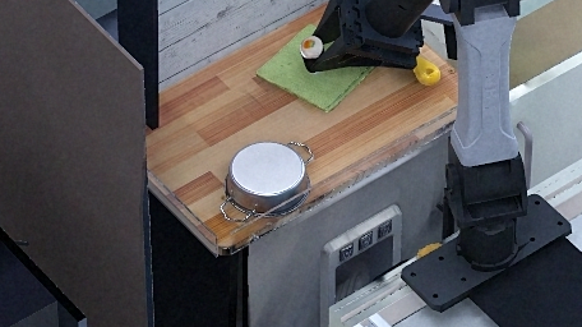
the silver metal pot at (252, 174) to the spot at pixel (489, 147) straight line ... 0.3 meters
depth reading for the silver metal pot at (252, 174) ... 4.4 meters
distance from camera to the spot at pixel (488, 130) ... 4.2 meters
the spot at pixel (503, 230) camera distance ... 4.2 meters
